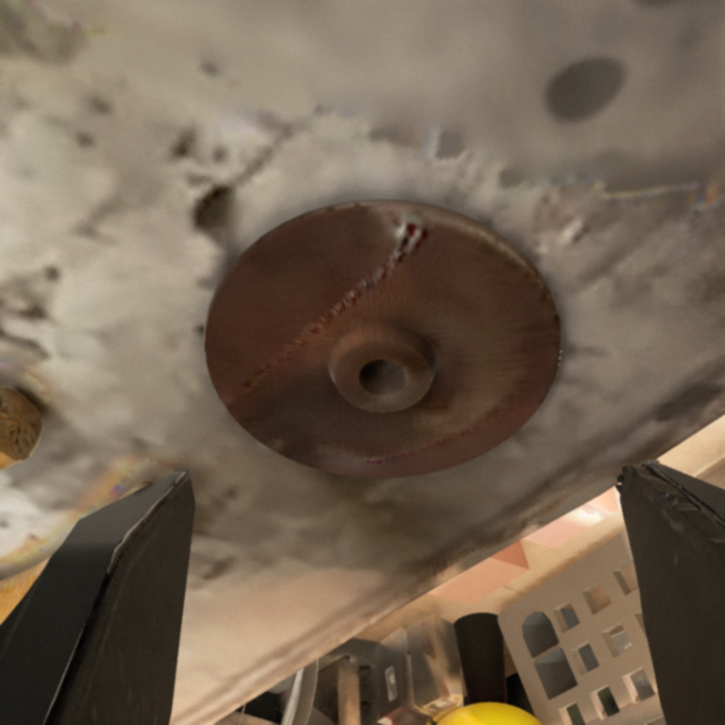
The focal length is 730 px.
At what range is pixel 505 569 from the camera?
163.2 cm

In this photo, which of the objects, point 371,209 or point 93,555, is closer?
point 93,555

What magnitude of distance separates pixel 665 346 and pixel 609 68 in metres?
0.052

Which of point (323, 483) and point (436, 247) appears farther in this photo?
point (323, 483)

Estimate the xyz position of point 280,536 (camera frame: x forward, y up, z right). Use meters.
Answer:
(0.163, -0.039, -0.018)

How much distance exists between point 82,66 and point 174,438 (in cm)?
7.1

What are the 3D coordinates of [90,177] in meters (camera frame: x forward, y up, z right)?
(0.104, 0.027, -0.039)

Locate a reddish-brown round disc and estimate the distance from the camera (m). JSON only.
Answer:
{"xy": [300, 337], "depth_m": 0.119}

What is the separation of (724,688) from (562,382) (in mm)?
66

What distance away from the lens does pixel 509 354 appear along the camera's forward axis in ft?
0.401

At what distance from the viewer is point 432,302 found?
11.5cm

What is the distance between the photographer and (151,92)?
9.6cm

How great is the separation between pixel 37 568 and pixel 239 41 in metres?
0.125

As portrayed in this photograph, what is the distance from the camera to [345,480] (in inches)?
5.89

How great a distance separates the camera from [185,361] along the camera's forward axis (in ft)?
0.419

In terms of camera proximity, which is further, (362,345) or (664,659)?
(362,345)

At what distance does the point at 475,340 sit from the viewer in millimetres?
120

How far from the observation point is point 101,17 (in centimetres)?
9.0
